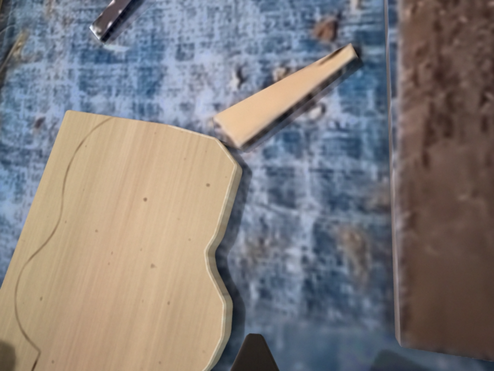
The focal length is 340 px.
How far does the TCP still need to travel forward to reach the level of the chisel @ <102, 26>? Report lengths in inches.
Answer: The chisel @ <102, 26> is 7in ahead.
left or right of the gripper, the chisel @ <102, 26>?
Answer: The chisel @ <102, 26>? left.
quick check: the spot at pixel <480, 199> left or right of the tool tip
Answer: Confirmed: right.
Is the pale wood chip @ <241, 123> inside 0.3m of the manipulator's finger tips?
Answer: Yes.
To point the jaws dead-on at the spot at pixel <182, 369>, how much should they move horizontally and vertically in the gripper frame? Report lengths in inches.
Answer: Shift 1in left and 2in down.
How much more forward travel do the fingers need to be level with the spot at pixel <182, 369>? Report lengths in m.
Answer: Still 0.04m.
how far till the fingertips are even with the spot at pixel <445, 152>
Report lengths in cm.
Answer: I'd say 6cm.
